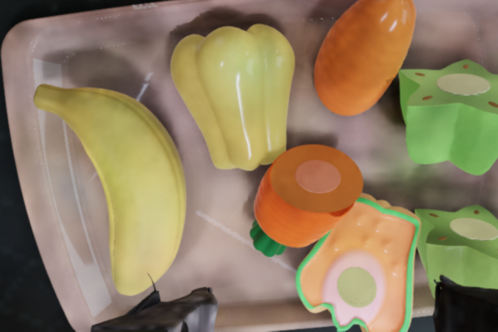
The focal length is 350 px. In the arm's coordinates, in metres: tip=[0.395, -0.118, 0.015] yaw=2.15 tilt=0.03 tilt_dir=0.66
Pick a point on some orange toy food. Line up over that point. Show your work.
Orange toy food: at (318, 188)
Spot straight below the gripper: (303, 217)
Gap right in the image ≈ 0.006 m
Gap up in the image ≈ 0.008 m
Image right, in the arm's axes = (cos(yaw), sin(yaw)) = (cos(2.15), sin(2.15)) = (-0.547, 0.837)
Image up, in the arm's axes = (-sin(yaw), cos(yaw)) = (-0.837, -0.547)
Move = gap right · image right + gap up · image up = 0.006 · (-0.547, 0.837) + 0.008 · (-0.837, -0.547) = (-0.010, 0.001) m
Goal = tip + move = (0.395, -0.118) + (-0.010, 0.001) = (0.385, -0.117) m
Length of the move = √((-0.010)² + 0.001²) = 0.010 m
Lined up before the move (within 0.02 m)? 0.010 < 0.02, so yes
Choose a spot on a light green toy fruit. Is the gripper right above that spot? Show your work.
Light green toy fruit: at (467, 112)
Spot straight below the gripper: (303, 217)
Gap right in the image ≈ 0.054 m
Gap up in the image ≈ 0.037 m
Image right, in the arm's axes = (cos(yaw), sin(yaw)) = (cos(2.15), sin(2.15)) = (-0.547, 0.837)
Image up, in the arm's axes = (-sin(yaw), cos(yaw)) = (-0.837, -0.547)
Move = gap right · image right + gap up · image up = 0.054 · (-0.547, 0.837) + 0.037 · (-0.837, -0.547) = (-0.061, 0.025) m
Goal = tip + move = (0.395, -0.118) + (-0.061, 0.025) = (0.334, -0.093) m
Length of the move = √((-0.061)² + 0.025²) = 0.066 m
Lined up (within 0.02 m)? 0.066 ≥ 0.02, so no
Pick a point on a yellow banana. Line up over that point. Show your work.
Yellow banana: at (146, 172)
Spot straight below the gripper: (303, 217)
Gap right in the image ≈ -0.057 m
Gap up in the image ≈ 0.015 m
Image right, in the arm's axes = (cos(yaw), sin(yaw)) = (cos(2.15), sin(2.15)) = (-0.547, 0.837)
Image up, in the arm's axes = (-sin(yaw), cos(yaw)) = (-0.837, -0.547)
Move = gap right · image right + gap up · image up = -0.057 · (-0.547, 0.837) + 0.015 · (-0.837, -0.547) = (0.019, -0.056) m
Goal = tip + move = (0.395, -0.118) + (0.019, -0.056) = (0.414, -0.174) m
Length of the move = √(0.019² + (-0.056)²) = 0.059 m
Lined up before the move (within 0.02 m)? 0.059 ≥ 0.02, so no
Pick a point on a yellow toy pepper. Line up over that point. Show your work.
Yellow toy pepper: at (234, 102)
Spot straight below the gripper: (303, 217)
Gap right in the image ≈ -0.025 m
Gap up in the image ≈ 0.040 m
Image right, in the arm's axes = (cos(yaw), sin(yaw)) = (cos(2.15), sin(2.15)) = (-0.547, 0.837)
Image up, in the arm's axes = (-sin(yaw), cos(yaw)) = (-0.837, -0.547)
Move = gap right · image right + gap up · image up = -0.025 · (-0.547, 0.837) + 0.040 · (-0.837, -0.547) = (-0.020, -0.043) m
Goal = tip + move = (0.395, -0.118) + (-0.020, -0.043) = (0.375, -0.161) m
Length of the move = √((-0.020)² + (-0.043)²) = 0.047 m
Lined up before the move (within 0.02 m)? 0.047 ≥ 0.02, so no
